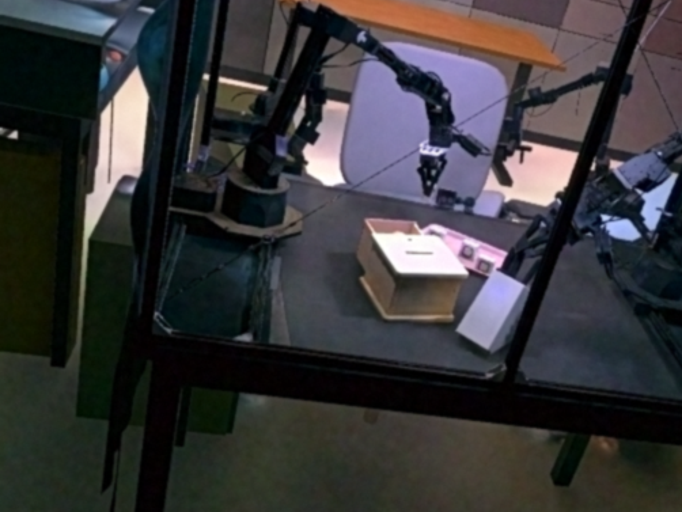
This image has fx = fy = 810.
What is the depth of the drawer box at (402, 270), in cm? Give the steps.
Actual span ≈ 20.5 cm
Opposite edges: (365, 270), (467, 270)
Span in the image = 467 - 365 = 102 px
Depth = focal length × actual span / span in the image = 810 × 20.5 / 102 = 162.8 cm
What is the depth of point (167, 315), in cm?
135.7
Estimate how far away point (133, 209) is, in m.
1.650
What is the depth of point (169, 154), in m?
1.140
